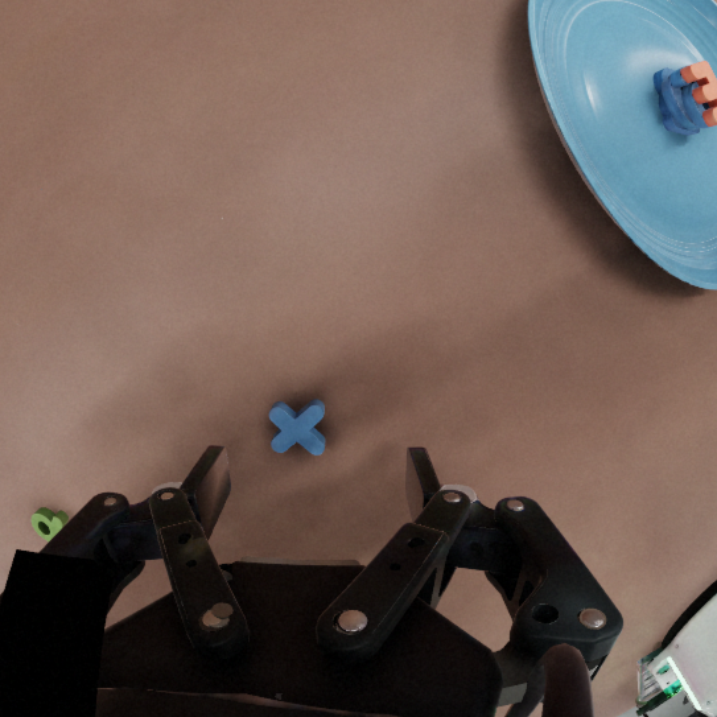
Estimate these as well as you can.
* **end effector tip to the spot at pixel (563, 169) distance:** 173 mm
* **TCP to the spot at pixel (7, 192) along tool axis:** 18 mm
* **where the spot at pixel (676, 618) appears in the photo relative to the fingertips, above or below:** below
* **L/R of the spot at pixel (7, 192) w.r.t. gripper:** left
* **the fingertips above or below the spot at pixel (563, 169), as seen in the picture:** below
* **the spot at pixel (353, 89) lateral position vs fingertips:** right: 14 mm
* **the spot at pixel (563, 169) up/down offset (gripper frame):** up: 132 mm
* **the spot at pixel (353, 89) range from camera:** 137 mm
